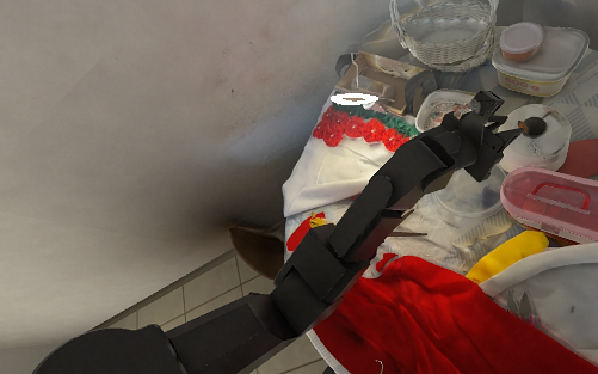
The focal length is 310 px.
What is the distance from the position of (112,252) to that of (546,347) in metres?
1.558

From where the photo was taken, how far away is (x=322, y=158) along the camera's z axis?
85.7 cm

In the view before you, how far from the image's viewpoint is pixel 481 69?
71.6cm

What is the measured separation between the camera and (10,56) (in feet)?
1.966

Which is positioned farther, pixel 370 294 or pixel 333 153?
pixel 333 153

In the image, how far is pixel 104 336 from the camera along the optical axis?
0.333 m

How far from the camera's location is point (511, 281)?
1.701 ft

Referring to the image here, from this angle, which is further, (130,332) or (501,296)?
(501,296)

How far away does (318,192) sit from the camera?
82.7 centimetres

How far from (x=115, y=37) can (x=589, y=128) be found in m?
0.967

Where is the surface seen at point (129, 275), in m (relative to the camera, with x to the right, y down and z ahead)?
(-0.932, 0.466, 1.724)

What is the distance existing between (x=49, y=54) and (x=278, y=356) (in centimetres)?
150.7

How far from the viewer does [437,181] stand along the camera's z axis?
44.4 centimetres

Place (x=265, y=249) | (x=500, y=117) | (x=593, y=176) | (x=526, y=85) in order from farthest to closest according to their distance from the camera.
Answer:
(x=265, y=249) > (x=526, y=85) > (x=593, y=176) > (x=500, y=117)

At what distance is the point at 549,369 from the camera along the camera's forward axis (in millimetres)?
478

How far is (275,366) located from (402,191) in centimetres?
141.5

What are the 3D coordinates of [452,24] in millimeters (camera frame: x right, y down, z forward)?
(365, -391, 712)

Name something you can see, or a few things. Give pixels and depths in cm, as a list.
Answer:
- lidded yellow tub [516,86]: 64.0 cm
- white wicker basket [470,25]: 68.6 cm
